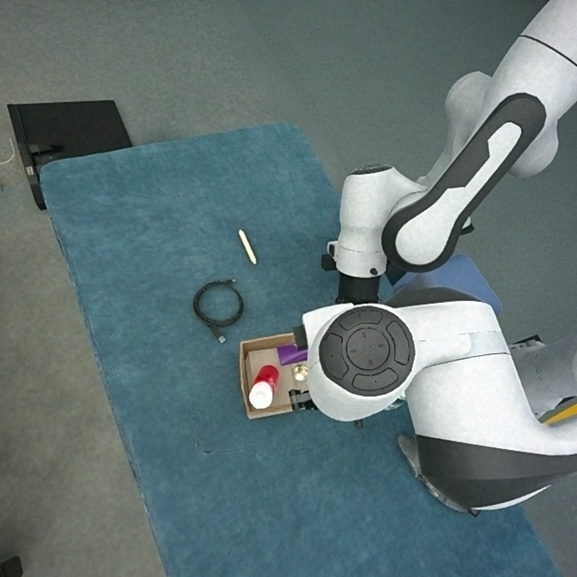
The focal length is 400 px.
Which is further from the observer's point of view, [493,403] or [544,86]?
[544,86]

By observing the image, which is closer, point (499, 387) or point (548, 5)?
point (499, 387)

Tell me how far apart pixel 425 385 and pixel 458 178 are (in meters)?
0.301

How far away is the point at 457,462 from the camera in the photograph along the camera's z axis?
0.301 meters

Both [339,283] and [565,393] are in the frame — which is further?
[565,393]

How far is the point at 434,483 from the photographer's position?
323 mm

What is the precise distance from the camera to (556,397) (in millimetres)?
830

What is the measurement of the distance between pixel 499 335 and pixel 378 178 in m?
0.343

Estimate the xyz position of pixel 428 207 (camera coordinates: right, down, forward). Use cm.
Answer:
(18.6, -10.7, 52.5)

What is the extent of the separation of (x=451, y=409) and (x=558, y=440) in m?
0.079

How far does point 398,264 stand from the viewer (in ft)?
1.884

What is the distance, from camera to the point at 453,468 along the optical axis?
11.89 inches

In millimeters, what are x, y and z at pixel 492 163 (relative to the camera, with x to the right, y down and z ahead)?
(254, -155, 493)

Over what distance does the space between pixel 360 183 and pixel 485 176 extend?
18.0cm

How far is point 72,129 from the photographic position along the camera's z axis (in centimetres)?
191.5

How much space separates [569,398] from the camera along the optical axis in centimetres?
97.7

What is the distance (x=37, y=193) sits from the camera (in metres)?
1.710
